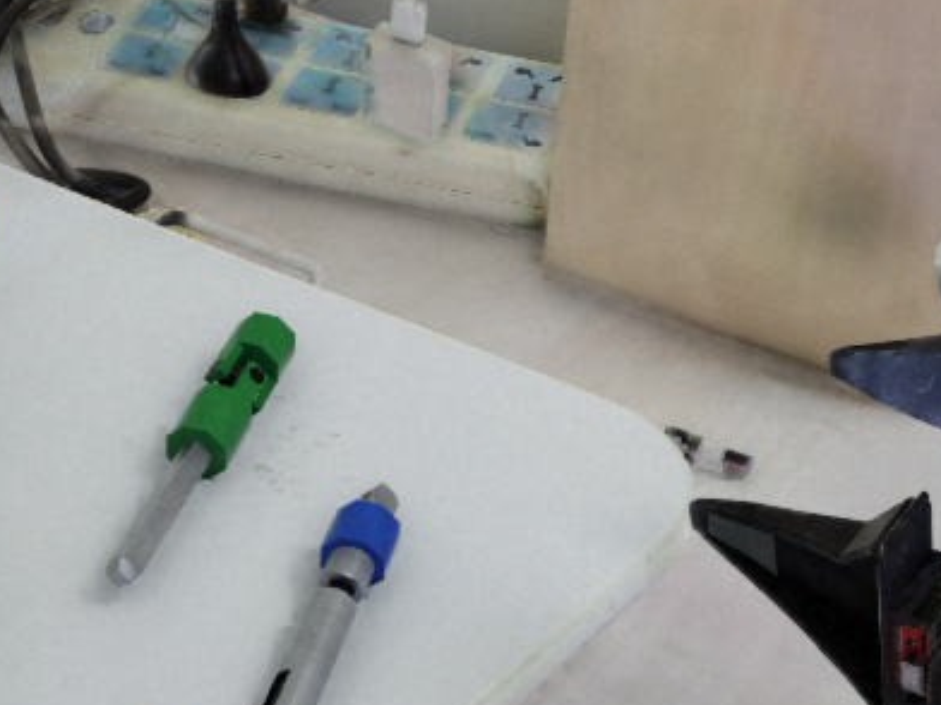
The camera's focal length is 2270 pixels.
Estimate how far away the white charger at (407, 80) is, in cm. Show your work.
Actual span ~ 3.6 cm
Edges: (362, 77), (448, 84)
Apparent span = sqrt((448 - 362)**2 + (84 - 77)**2) = 86 px
Distance = focal length * actual span / apparent span = 2270 * 3.6 / 86 = 95.0 cm
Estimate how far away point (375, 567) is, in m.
0.680
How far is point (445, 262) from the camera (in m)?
0.941
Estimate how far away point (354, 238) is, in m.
0.948
